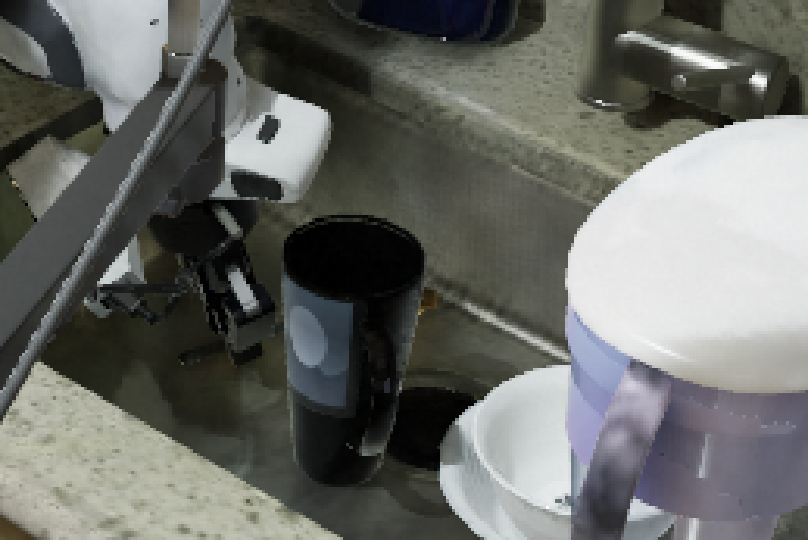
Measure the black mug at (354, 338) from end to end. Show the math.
Real size ~ 17.0 cm
Edges: (354, 216), (354, 486)
Size in pixels = 486 - 216 = 270 px
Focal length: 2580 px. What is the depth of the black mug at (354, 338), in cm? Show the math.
Distance = focal length * real size / size in pixels = 2580 * 17.0 / 270 = 162.4 cm
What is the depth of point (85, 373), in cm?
169.4
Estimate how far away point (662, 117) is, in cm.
168.8
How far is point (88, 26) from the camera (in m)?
1.466
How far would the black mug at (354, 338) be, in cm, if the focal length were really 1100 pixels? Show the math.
Distance = focal length * real size / size in pixels = 1100 * 17.0 / 270 = 69.3 cm
